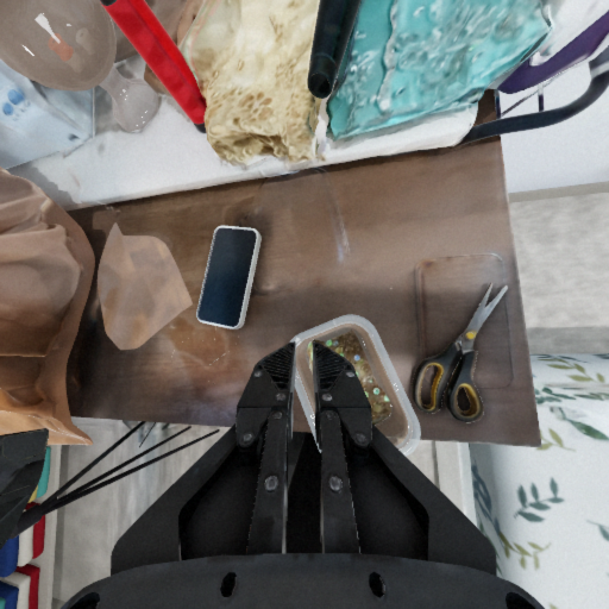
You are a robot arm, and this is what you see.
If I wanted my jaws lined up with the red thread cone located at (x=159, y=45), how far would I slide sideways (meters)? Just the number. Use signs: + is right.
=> -0.155
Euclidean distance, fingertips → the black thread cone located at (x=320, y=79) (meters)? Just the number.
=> 0.302
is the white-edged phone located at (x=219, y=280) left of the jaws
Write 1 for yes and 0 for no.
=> 1
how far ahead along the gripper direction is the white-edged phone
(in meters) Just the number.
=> 0.154
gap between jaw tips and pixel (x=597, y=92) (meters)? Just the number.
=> 0.420
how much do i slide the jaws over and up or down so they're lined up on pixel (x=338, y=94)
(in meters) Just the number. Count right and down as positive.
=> (0.033, -0.260)
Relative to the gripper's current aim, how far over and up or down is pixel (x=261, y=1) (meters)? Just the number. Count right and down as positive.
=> (-0.055, -0.366)
